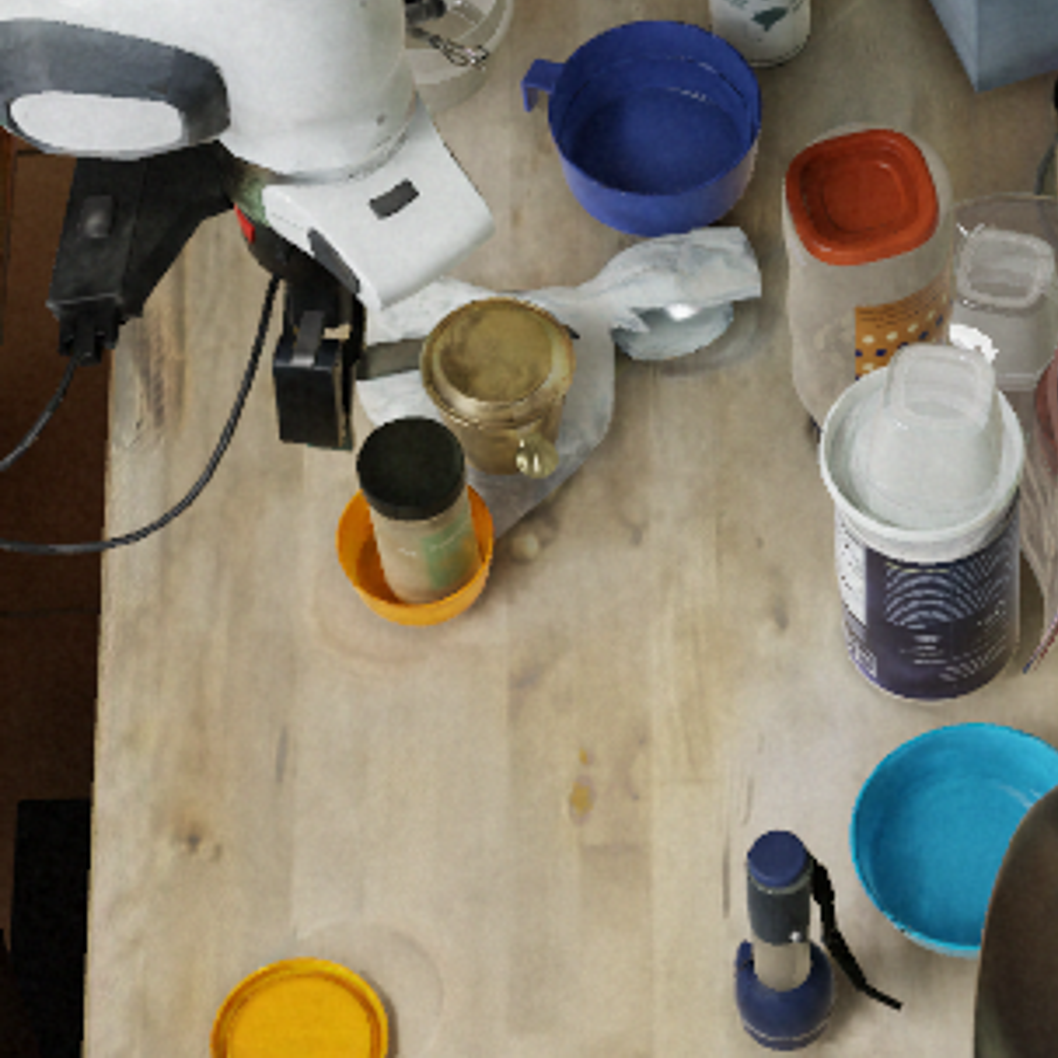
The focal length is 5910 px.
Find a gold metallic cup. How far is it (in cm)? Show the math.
Location: (518, 354)
Opposite edges: (477, 471), (509, 297)
Size in the image = √((509 − 477)² + (471 − 297)²) = 177 px
Actual size ≈ 8.7 cm
Depth = focal length × actual size ÷ size in the image = 5910 × 8.7 ÷ 177 = 290.5 cm
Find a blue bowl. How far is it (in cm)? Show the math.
Location: (644, 151)
Opposite edges: (612, 28), (698, 229)
Size in the image = √((698 − 612)² + (229 − 28)²) = 219 px
Actual size ≈ 11.1 cm
Depth = focal length × actual size ÷ size in the image = 5910 × 11.1 ÷ 219 = 299.5 cm
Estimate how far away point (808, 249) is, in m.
2.69
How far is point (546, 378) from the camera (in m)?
2.81
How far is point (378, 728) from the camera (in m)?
2.79
